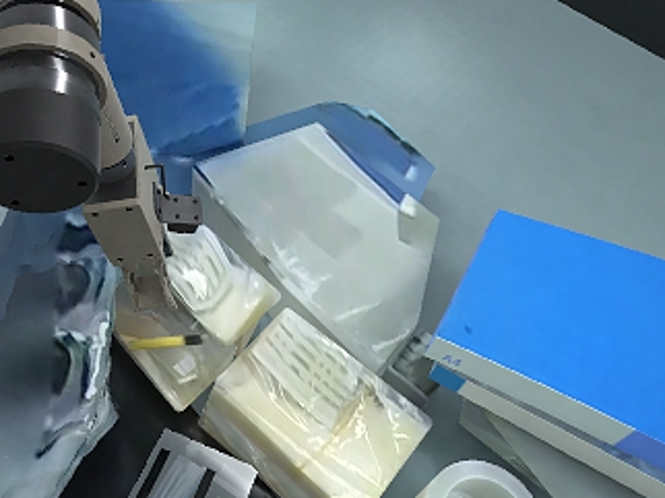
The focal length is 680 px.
What distance separates the clear striped sheet at (174, 494) from the camera? Round it.
Approx. 67 cm
What's the minimum gripper opening that fits around the cream wrapped pack at (339, 430)? Round it.
Approx. 19 cm
How far does the camera sit from the cream wrapped pack at (339, 430)? Round it.
Approx. 65 cm
